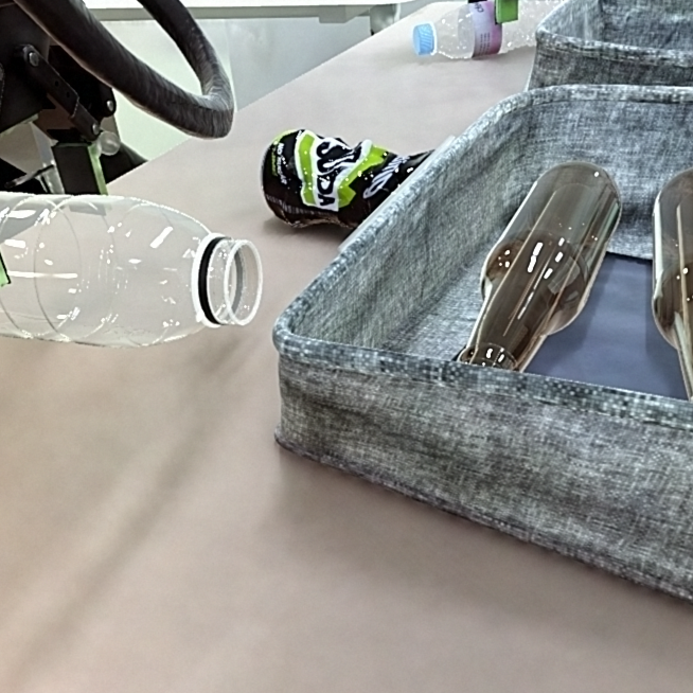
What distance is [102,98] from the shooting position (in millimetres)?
438

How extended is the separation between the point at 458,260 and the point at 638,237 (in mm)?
115

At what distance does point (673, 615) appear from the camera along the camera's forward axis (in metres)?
0.249

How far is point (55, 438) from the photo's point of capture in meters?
0.363

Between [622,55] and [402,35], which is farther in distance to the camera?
[402,35]

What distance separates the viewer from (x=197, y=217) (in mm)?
580

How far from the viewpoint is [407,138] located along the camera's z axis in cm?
69.6

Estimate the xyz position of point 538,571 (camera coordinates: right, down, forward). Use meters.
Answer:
(0.067, 0.078, 0.270)

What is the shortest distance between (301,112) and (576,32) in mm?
264

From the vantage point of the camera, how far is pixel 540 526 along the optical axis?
0.275m

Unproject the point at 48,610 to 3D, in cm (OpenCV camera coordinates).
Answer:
(-10.4, 9.3, 27.4)

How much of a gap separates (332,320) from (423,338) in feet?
0.262

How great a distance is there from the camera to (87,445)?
0.356 m

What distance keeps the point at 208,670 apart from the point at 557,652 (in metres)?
0.111

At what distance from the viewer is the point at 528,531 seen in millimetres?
279

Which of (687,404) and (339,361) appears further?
(339,361)

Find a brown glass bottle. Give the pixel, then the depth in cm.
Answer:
[574,246], 37.6 cm

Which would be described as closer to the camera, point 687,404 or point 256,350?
point 687,404
